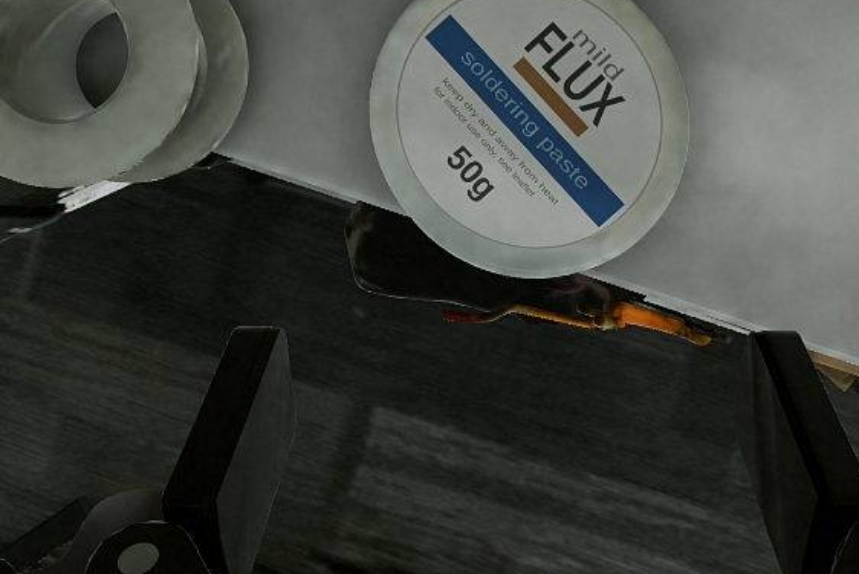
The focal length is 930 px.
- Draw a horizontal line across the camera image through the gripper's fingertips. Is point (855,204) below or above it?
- above
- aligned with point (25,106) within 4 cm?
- no
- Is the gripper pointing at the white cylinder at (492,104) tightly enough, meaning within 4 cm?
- yes
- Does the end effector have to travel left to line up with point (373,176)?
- yes
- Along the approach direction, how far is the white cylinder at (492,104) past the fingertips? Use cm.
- about 3.8 cm
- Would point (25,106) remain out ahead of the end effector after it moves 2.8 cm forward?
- yes
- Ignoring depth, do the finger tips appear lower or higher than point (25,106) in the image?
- lower
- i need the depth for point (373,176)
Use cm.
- about 21.0 cm
